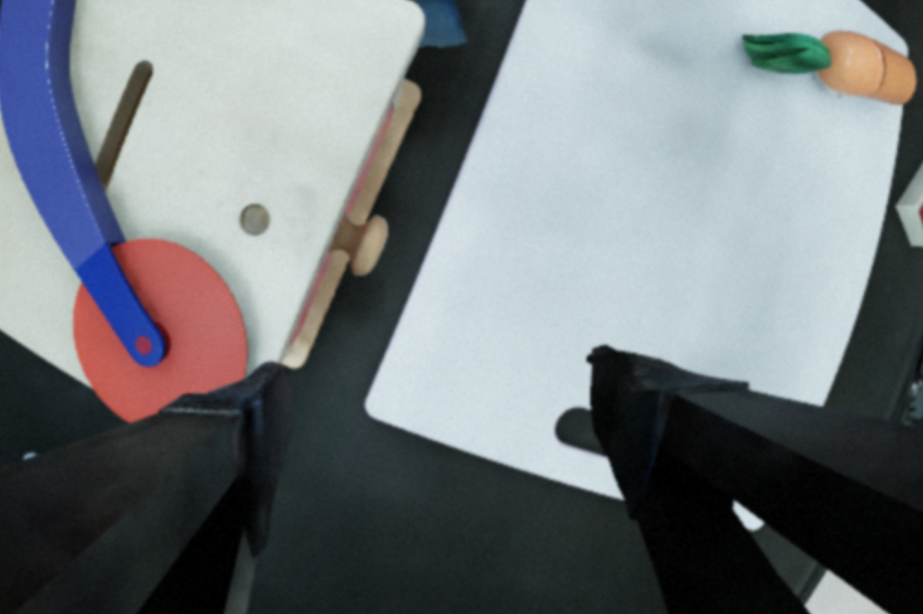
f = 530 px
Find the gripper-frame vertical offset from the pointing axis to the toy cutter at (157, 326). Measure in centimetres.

1.3 centimetres down

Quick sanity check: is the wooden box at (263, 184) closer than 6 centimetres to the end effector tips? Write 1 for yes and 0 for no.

0

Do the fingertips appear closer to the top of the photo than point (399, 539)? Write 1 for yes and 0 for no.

1

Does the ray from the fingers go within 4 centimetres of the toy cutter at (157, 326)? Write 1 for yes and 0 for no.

0

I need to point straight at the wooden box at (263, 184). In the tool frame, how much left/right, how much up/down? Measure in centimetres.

4.6 centimetres left / 2.1 centimetres up

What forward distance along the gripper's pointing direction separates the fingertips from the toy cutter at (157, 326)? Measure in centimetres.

approx. 4.1 centimetres

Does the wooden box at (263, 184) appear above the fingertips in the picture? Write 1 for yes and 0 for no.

1

